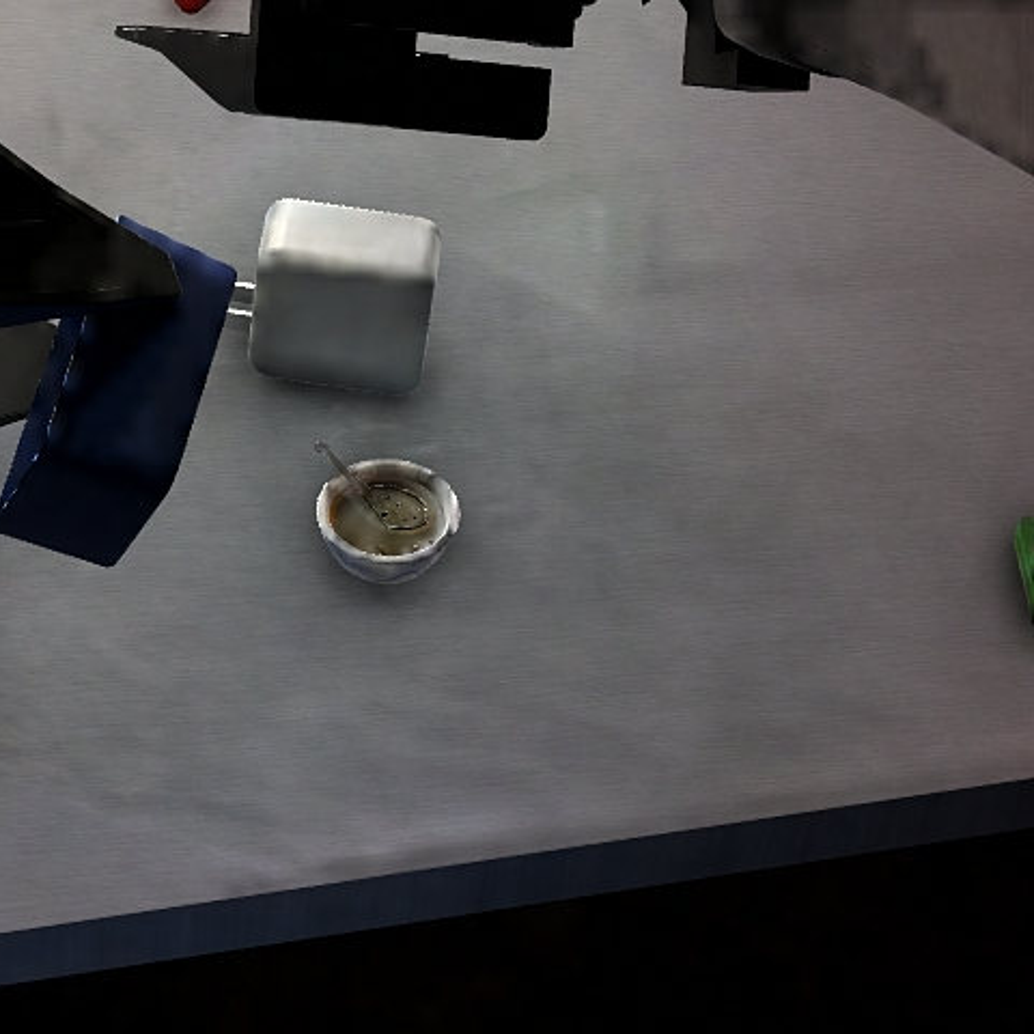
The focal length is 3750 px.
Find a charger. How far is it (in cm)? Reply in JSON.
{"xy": [367, 306], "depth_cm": 115.3}
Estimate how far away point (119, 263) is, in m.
0.95
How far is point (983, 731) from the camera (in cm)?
110.1
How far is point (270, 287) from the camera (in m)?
1.15
